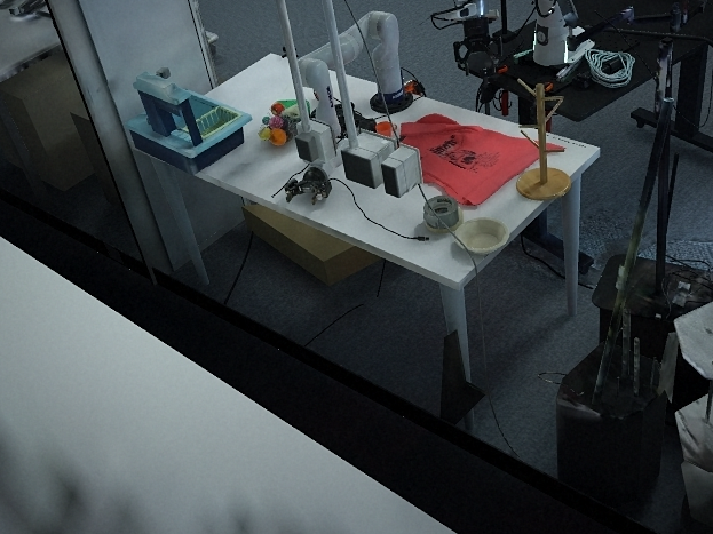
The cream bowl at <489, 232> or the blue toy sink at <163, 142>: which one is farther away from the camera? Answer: Comparing the blue toy sink at <163, 142> and the cream bowl at <489, 232>, the more distant object is the blue toy sink.
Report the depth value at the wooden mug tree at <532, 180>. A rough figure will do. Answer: From where the picture was taken, the wooden mug tree at <532, 180> is about 9 feet away.
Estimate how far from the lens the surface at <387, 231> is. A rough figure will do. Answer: The surface at <387, 231> has a depth from the camera of 9 feet.
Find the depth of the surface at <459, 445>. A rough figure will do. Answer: Along the camera's viewing axis, the surface at <459, 445> is 10 feet out.
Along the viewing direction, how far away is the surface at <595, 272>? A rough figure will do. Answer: Seen from the camera, the surface at <595, 272> lies at a depth of 12 feet.
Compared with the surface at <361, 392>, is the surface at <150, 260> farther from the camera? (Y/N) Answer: Y
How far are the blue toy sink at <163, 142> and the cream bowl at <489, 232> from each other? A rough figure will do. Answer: In the real scene, the blue toy sink at <163, 142> and the cream bowl at <489, 232> are separated by 4 feet, point to point.
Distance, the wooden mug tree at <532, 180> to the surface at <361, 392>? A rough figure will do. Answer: Straight-line distance, the wooden mug tree at <532, 180> to the surface at <361, 392>: 3 feet.
